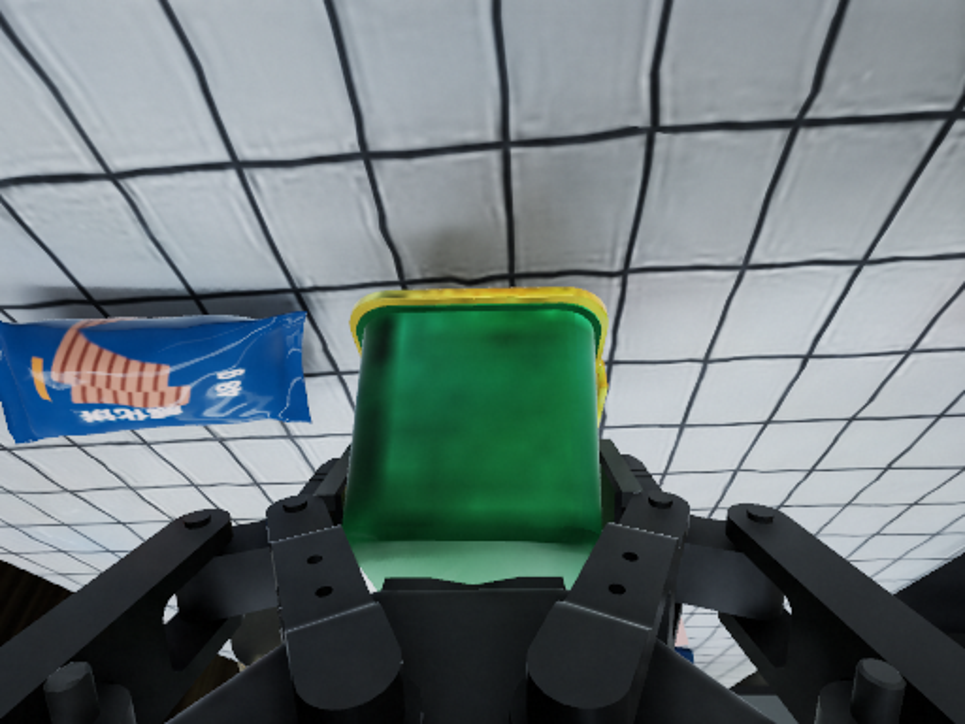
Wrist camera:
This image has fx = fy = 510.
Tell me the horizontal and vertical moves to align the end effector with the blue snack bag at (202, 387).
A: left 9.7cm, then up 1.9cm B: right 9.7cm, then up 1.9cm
A: left 9.7cm, then up 1.9cm
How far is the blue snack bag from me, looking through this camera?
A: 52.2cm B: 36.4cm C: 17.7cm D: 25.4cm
C: 17.7cm
